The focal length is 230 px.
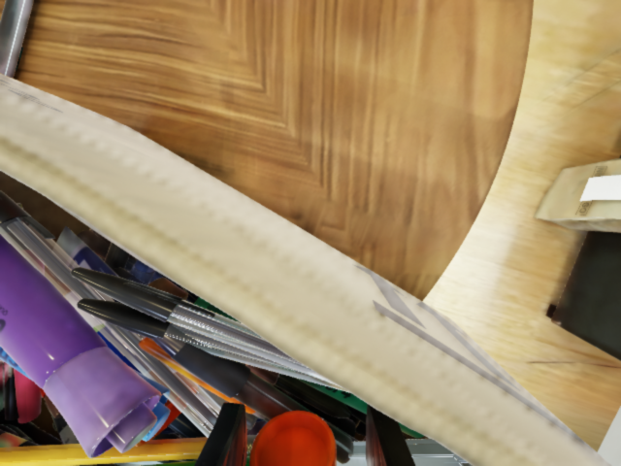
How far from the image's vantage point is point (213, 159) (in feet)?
0.460

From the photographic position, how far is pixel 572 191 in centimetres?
89.1

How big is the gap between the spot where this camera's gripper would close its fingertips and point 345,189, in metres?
0.109

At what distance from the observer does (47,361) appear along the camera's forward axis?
6.2 cm

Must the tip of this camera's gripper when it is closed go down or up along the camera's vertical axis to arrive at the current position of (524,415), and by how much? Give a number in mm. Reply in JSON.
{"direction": "up", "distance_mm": 26}

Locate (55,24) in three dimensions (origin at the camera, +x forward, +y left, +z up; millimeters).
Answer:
(140, 154, 125)

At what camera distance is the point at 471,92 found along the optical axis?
0.408 feet

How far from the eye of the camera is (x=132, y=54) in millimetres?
138

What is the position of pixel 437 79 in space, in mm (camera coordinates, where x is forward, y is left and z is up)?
(125, -68, 83)

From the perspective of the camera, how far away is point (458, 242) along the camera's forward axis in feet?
0.436

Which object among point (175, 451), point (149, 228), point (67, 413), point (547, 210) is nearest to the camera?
point (149, 228)

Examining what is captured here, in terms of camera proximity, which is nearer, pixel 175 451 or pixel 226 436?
pixel 226 436

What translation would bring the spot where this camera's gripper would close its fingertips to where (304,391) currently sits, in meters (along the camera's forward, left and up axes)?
(0.027, 0.002, -0.006)

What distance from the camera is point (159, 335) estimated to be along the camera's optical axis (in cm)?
7.3

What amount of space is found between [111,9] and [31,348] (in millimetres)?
183

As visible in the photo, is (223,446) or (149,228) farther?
(223,446)

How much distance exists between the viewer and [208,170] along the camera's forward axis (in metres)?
0.141

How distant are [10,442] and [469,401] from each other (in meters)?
0.201

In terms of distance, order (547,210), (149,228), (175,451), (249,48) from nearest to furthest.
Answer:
1. (149,228)
2. (175,451)
3. (249,48)
4. (547,210)

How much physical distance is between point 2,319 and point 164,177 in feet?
0.202

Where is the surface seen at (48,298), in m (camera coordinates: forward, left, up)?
(0.073, 0.082, -0.020)

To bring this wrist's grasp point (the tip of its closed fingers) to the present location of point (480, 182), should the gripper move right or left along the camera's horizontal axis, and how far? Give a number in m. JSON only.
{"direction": "right", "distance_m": 0.095}

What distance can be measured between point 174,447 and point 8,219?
108 millimetres

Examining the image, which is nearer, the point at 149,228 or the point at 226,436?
the point at 149,228

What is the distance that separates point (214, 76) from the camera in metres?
0.135

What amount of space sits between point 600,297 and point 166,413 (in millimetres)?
1354

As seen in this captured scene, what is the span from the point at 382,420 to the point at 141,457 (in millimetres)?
105
